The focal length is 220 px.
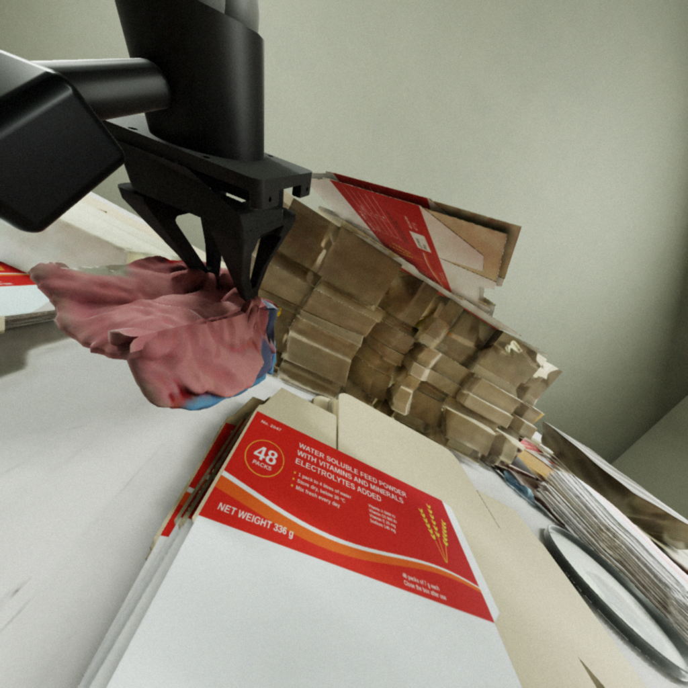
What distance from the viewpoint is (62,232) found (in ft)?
0.744

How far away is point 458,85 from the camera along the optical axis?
3.776 feet

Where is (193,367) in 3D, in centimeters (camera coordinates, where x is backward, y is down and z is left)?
(-13.3, 1.4, 9.1)

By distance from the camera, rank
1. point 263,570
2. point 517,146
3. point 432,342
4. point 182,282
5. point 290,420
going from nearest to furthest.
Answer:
point 263,570
point 182,282
point 290,420
point 432,342
point 517,146

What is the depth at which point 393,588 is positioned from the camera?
5.72 inches

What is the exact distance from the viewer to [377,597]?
5.35 inches

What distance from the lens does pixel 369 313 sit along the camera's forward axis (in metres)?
0.350

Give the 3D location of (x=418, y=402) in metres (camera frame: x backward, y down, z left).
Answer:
(-0.399, 0.106, -0.134)

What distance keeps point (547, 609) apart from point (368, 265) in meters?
0.410

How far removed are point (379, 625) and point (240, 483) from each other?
113 millimetres

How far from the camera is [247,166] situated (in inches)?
4.45

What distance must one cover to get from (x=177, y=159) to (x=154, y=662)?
206 mm

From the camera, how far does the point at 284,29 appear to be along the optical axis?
1.038 meters

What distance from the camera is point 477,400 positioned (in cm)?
39.0

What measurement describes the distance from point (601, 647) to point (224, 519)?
36.6cm

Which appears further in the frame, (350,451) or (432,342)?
(432,342)

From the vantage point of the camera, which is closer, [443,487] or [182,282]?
[182,282]
